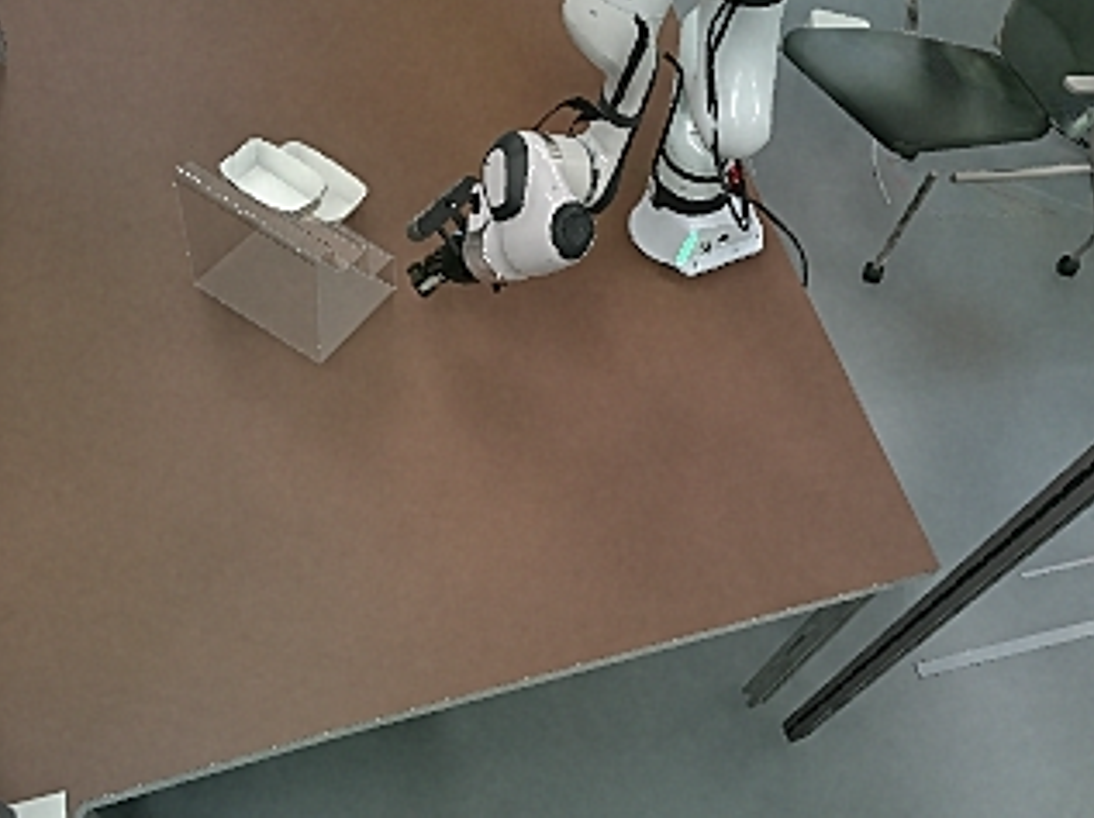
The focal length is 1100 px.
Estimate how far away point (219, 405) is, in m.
1.48
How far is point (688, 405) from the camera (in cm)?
164.2
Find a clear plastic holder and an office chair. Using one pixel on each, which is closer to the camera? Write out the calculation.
Clear plastic holder: at (264, 264), depth ≈ 142.8 cm
Office chair: at (1085, 22), depth ≈ 249.2 cm
Compare the depths: 142.8 < 249.2
Answer: clear plastic holder
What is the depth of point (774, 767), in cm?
208.4
